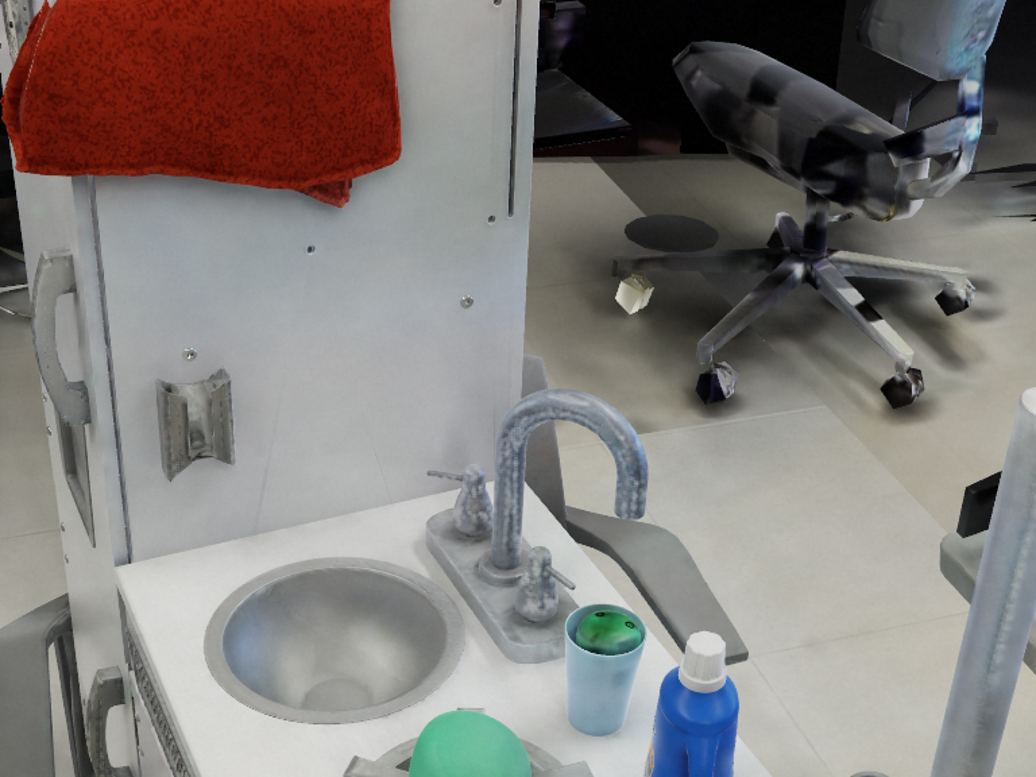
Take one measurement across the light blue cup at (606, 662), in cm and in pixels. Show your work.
True size ~ 7.8 cm
Opposite edges: (606, 603), (606, 735)
Apparent size = 735 - 603 = 132 px
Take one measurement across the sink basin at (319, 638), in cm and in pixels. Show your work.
True size ~ 16.5 cm
Opposite edges: (204, 640), (465, 640)
Apparent size = 465 - 204 = 261 px
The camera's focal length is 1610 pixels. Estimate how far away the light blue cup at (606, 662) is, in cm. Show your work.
Depth = focal length * true size / apparent size = 1610 * 7.8 / 132 = 95.1 cm
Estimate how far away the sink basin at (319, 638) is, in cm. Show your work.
Depth = focal length * true size / apparent size = 1610 * 16.5 / 261 = 101.8 cm
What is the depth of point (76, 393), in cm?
104.4
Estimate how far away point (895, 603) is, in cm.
250.2
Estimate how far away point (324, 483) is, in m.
1.127
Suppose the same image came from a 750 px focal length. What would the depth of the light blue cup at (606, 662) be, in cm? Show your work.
Depth = focal length * true size / apparent size = 750 * 7.8 / 132 = 44.3 cm
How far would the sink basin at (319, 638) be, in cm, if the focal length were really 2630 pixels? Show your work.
Depth = focal length * true size / apparent size = 2630 * 16.5 / 261 = 166.3 cm
